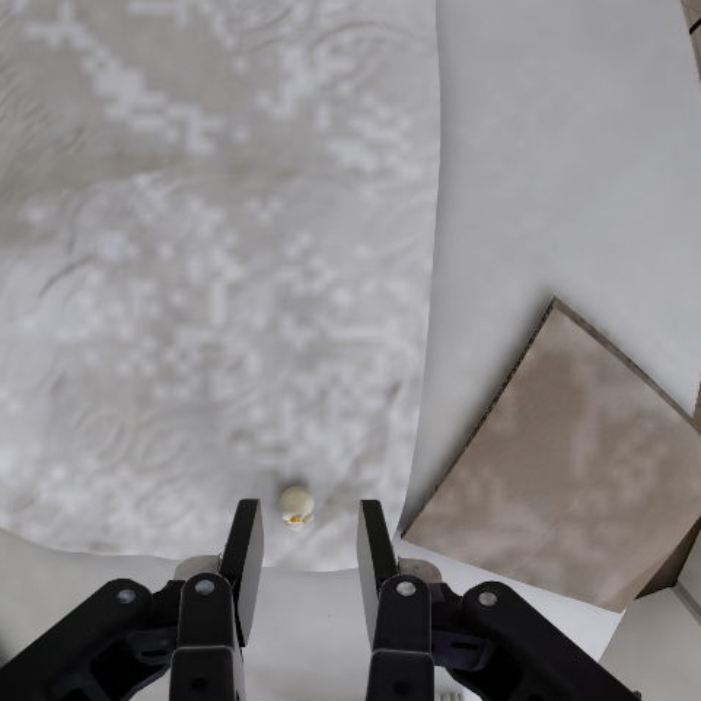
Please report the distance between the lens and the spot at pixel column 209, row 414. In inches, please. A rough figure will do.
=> 6 inches
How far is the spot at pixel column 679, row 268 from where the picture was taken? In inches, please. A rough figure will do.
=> 6 inches
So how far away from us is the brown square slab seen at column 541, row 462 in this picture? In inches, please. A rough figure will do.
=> 6 inches
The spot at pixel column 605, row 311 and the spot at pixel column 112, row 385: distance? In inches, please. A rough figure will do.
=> 7 inches
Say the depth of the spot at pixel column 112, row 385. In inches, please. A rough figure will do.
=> 5 inches
